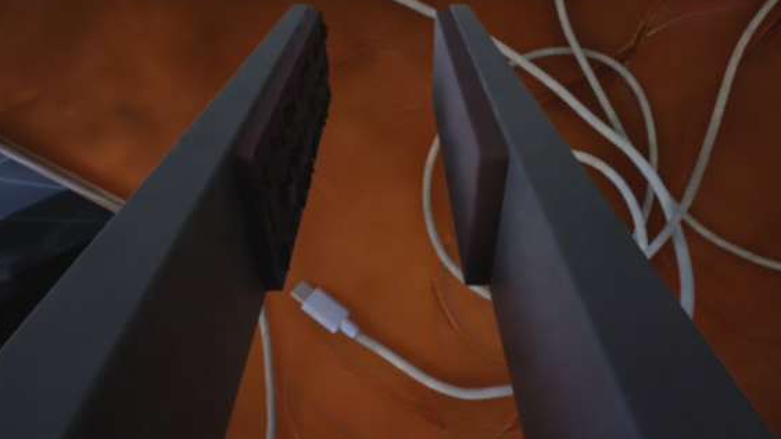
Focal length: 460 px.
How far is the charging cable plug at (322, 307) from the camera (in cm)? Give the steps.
True size ≈ 3.1 cm
Edge pixels: (296, 287), (356, 333)
Size in the image = √((356 - 296)² + (333 - 287)²) = 76 px
Depth = focal length · true size / size in the image = 460 · 3.1 / 76 = 18.8 cm
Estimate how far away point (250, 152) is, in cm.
4.5
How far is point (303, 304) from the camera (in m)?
0.188
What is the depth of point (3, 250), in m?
0.178
